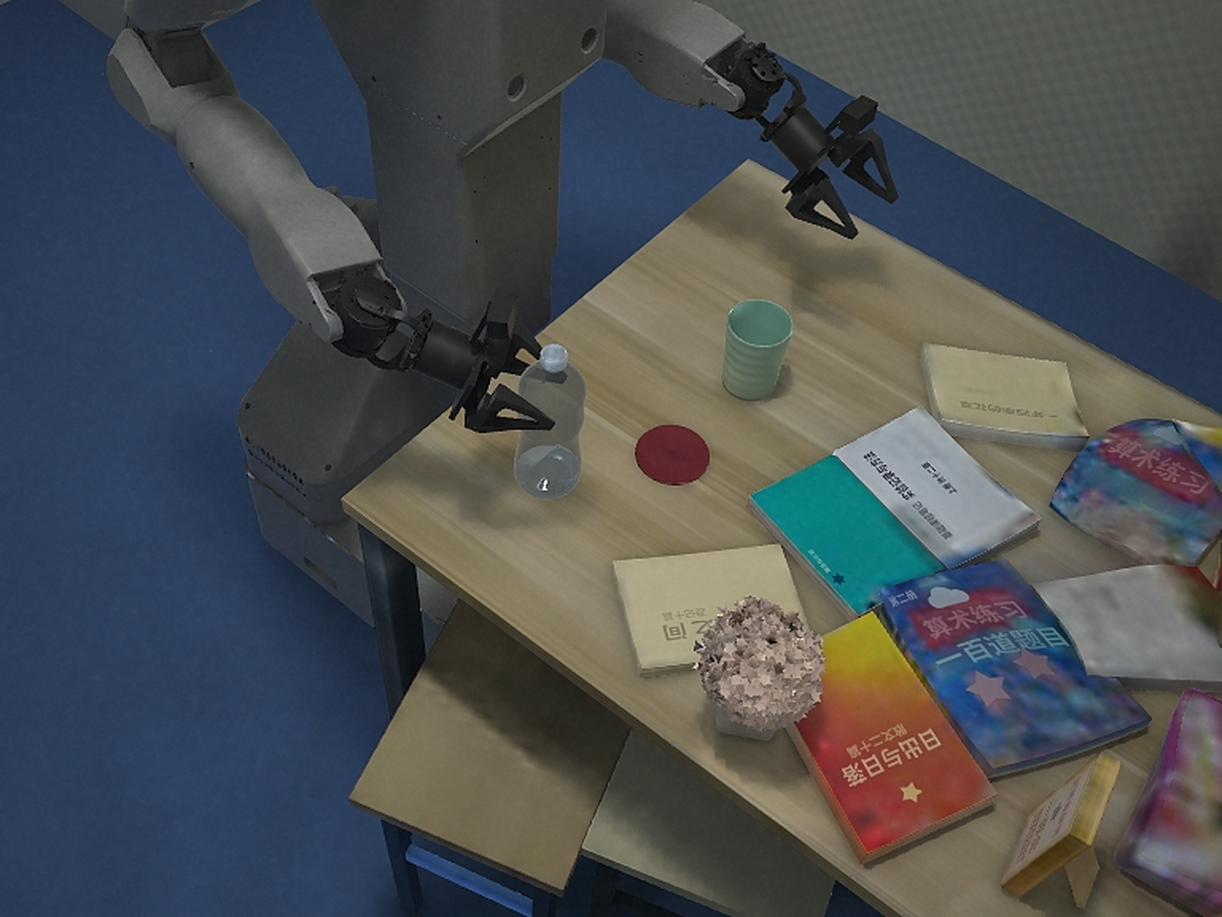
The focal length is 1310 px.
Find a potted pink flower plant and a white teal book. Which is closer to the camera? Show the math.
Potted pink flower plant: pixel (767, 674), depth ≈ 122.6 cm
White teal book: pixel (952, 530), depth ≈ 150.6 cm
Compare the depths: 122.6 < 150.6
Closer: potted pink flower plant
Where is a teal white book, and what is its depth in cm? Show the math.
Pixel: (813, 505)
Edge pixels: (789, 476), (889, 587)
Size in pixels = √((889 - 789)² + (587 - 476)²) = 149 px
Physical size ≈ 17.8 cm
Distance = focal length · physical size / size in pixels = 1310 · 17.8 / 149 = 156.5 cm
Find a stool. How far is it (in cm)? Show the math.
Pixel: (505, 784)
Edge pixels: (386, 729), (583, 839)
Size in pixels = √((583 - 386)² + (839 - 729)²) = 226 px
Physical size ≈ 28.3 cm
Distance = focal length · physical size / size in pixels = 1310 · 28.3 / 226 = 164.0 cm
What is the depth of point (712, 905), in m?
1.537
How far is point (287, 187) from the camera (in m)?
1.369
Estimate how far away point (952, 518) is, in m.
1.517
